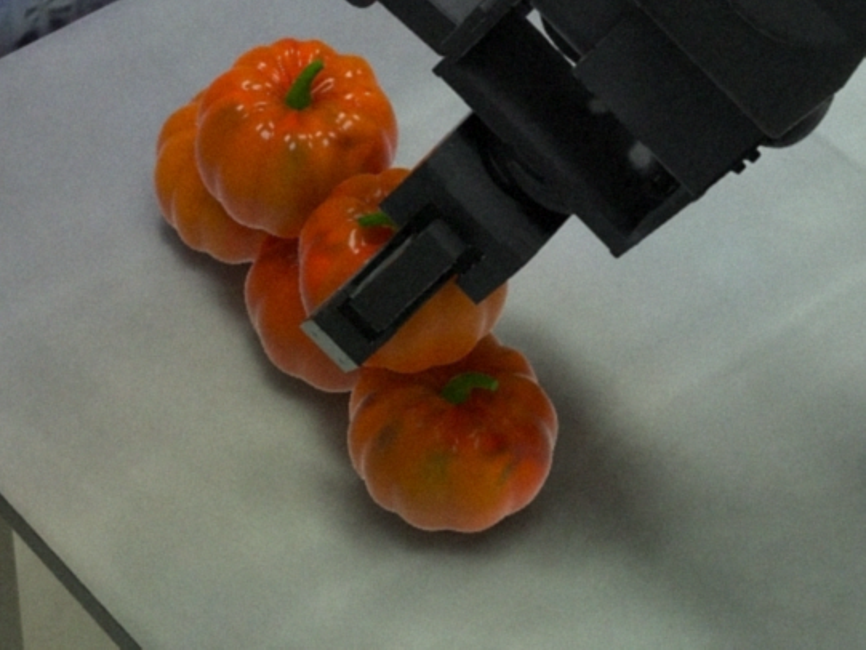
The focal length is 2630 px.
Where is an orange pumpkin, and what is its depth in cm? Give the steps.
Pixel: (458, 426)
Edge pixels: (355, 470), (555, 410)
Span in the image = sqrt((555 - 355)^2 + (470 - 410)^2) = 209 px
True span ≈ 8.6 cm
Distance = focal length * true span / span in the image = 2630 * 8.6 / 209 = 108.2 cm
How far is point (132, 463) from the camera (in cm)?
112.0
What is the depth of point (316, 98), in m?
1.110
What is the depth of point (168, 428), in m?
1.133
